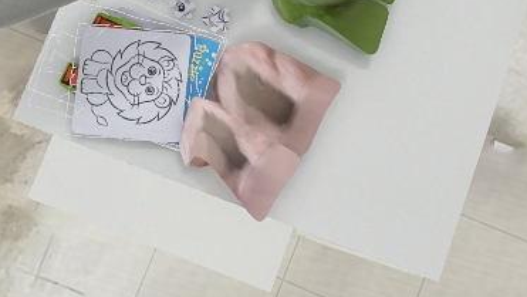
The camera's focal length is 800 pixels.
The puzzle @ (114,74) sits 39.2 inches from the camera.
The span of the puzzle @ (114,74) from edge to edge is 6.0 inches.
